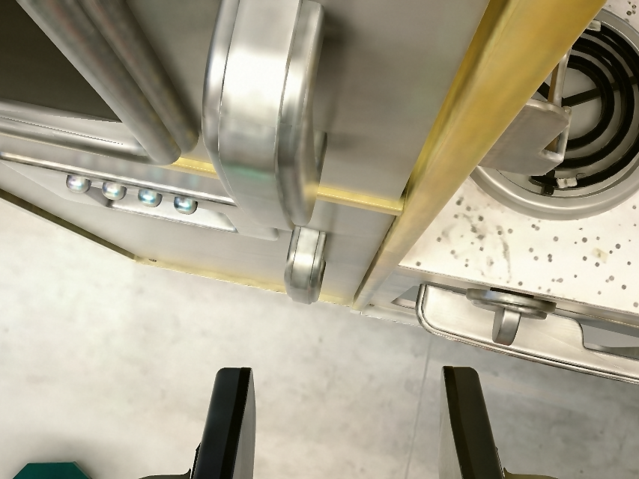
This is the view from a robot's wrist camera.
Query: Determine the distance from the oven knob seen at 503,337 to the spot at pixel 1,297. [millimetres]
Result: Best guess: 736 millimetres.
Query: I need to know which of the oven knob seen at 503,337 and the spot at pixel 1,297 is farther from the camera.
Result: It would be the spot at pixel 1,297.
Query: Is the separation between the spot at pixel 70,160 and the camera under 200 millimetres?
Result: No
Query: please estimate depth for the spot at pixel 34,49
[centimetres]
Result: Roughly 21.8 centimetres from the viewpoint.
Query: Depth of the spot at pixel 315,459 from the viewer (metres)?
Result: Roughly 1.046 metres from the viewpoint.
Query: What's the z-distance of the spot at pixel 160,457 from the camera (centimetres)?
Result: About 104.7 centimetres.
